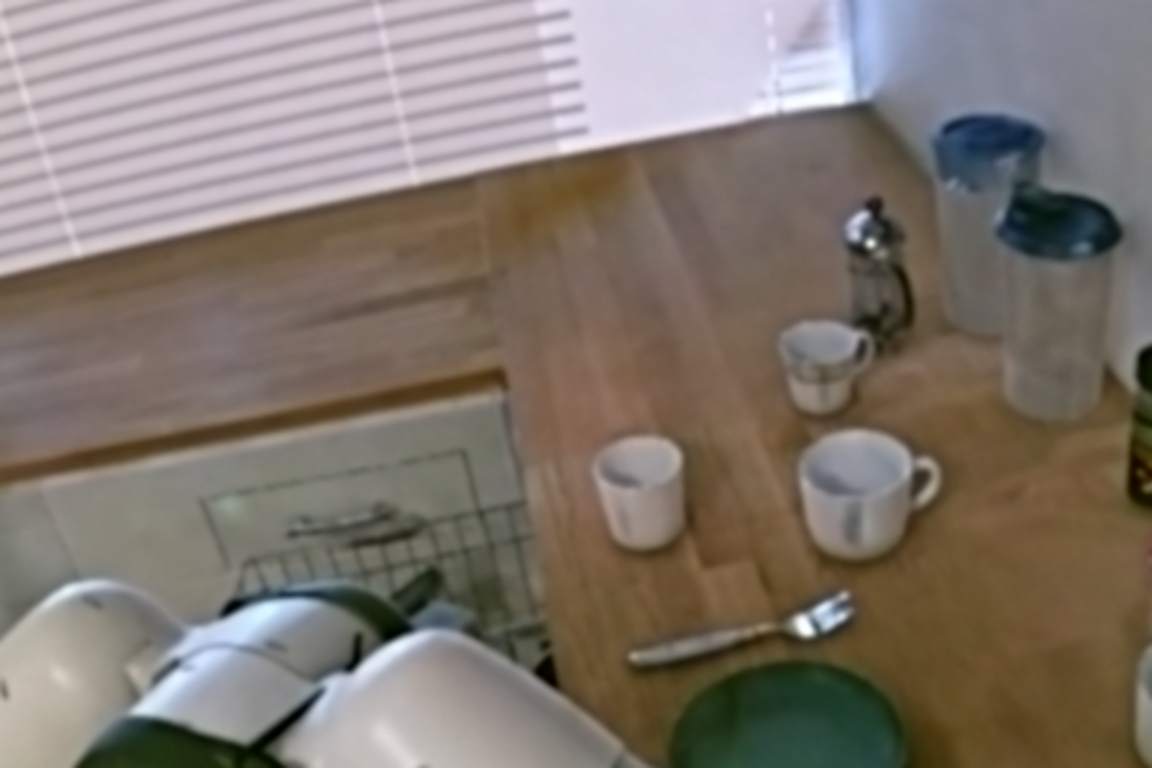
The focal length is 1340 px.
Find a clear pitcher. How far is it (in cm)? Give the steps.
Pixel: (1050, 377)
Edges: (1031, 416), (1064, 192)
Apparent size = sqrt((1064 - 1031)^2 + (416 - 192)^2) = 226 px
Real size ≈ 23.6 cm
Distance = focal length * real size / apparent size = 1340 * 23.6 / 226 = 139.9 cm
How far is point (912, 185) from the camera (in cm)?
185.0
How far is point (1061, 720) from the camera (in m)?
1.01
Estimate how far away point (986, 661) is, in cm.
107.9
